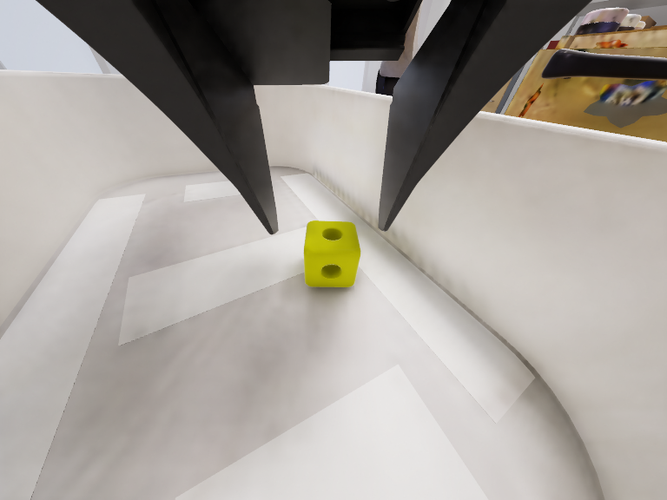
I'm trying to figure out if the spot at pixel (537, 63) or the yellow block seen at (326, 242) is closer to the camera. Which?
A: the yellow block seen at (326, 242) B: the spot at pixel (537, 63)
A: the yellow block seen at (326, 242)
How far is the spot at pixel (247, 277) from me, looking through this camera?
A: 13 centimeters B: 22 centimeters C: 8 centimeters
A: 13 centimeters
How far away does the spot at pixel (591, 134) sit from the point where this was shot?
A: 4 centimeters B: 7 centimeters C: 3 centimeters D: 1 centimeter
B: 7 centimeters
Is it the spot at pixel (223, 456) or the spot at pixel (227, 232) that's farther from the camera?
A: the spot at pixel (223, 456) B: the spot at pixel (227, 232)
B: the spot at pixel (227, 232)
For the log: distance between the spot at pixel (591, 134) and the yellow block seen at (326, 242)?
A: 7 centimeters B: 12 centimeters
B: 12 centimeters
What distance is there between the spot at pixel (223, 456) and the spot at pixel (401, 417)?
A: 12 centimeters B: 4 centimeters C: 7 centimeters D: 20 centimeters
C: 7 centimeters
